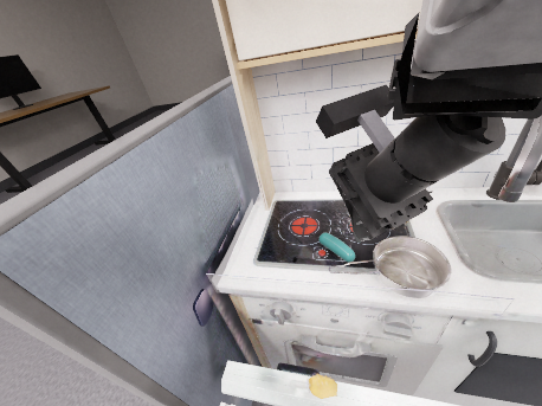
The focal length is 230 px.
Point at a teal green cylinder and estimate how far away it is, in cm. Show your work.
Location: (346, 255)
Edges: (320, 234), (354, 259)
Span in pixels = √((354 − 320)² + (259 − 234)²) = 42 px
Real span ≈ 6.9 cm
Depth = focal length × real span / span in pixels = 230 × 6.9 / 42 = 37.8 cm
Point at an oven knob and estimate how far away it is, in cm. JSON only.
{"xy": [395, 321], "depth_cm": 34.6}
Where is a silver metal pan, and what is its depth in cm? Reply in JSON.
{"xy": [418, 263], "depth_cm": 36.2}
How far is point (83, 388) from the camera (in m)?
0.90
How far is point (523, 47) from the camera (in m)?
0.09
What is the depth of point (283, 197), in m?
0.57
